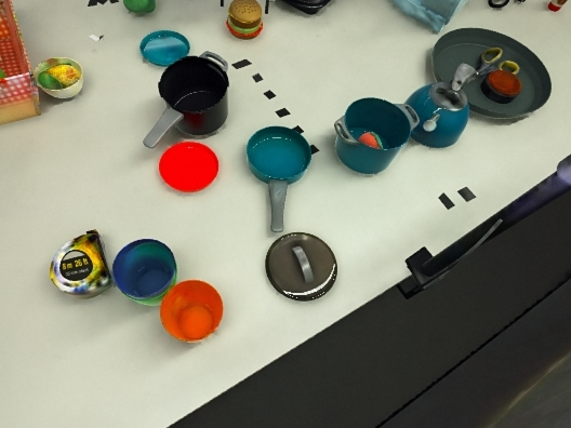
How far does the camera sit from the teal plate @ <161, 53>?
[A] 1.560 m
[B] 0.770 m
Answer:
[B]
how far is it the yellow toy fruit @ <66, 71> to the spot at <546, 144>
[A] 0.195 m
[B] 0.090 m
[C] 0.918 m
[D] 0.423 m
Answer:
[C]
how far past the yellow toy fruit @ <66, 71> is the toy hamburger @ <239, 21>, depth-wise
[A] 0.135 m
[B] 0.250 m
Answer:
[A]
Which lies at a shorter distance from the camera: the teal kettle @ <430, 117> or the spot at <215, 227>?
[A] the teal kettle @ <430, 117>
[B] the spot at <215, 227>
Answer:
[B]
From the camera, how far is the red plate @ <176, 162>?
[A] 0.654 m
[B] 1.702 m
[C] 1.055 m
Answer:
[A]
